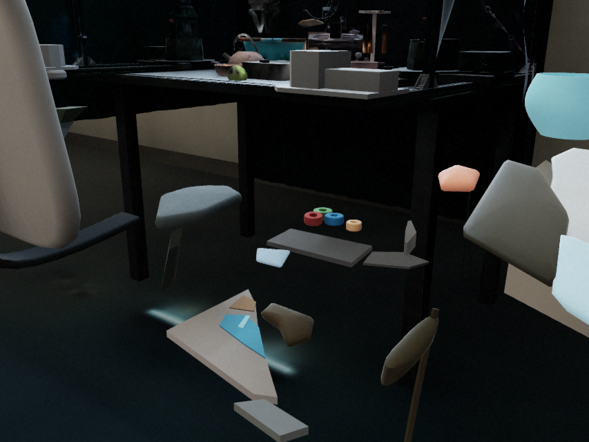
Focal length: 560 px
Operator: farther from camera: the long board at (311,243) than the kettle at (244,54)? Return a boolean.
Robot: false
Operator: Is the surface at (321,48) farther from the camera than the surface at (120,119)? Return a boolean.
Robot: false
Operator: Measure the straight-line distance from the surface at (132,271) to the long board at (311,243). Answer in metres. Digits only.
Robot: 1.33
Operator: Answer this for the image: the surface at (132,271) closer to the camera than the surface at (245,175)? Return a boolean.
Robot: true
